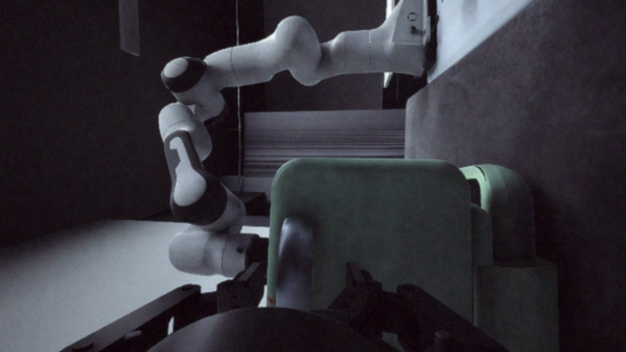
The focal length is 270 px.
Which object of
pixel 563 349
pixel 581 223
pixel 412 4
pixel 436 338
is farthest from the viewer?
pixel 412 4

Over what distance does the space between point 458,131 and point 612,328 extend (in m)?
0.36

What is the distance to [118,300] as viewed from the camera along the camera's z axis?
1.12 meters

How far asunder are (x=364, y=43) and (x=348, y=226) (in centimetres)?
61.5

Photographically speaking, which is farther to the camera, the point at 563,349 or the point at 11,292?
the point at 11,292

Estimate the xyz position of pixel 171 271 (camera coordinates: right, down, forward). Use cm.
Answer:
(-69.3, 46.3, 135.9)

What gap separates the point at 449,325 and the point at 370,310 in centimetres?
2.9

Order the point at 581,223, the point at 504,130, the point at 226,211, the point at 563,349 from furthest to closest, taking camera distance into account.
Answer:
1. the point at 226,211
2. the point at 504,130
3. the point at 563,349
4. the point at 581,223

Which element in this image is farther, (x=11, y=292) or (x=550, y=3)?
(x=11, y=292)

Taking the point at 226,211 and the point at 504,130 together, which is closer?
the point at 504,130

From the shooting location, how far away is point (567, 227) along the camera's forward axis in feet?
0.73

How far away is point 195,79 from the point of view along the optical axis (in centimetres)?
70.8

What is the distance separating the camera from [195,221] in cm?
50.2

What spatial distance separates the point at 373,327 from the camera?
0.12m

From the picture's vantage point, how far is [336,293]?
0.21m

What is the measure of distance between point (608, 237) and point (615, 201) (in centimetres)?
2.7

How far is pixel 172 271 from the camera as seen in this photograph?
4.457 ft

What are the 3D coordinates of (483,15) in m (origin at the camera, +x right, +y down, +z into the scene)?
(0.247, -0.233, 0.372)

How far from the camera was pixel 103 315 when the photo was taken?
1.03 meters

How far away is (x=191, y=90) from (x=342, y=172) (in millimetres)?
652

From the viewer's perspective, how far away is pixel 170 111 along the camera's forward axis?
711mm

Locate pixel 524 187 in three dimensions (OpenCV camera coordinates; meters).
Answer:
(0.195, 0.010, 0.242)

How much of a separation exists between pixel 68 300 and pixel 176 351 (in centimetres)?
152.0
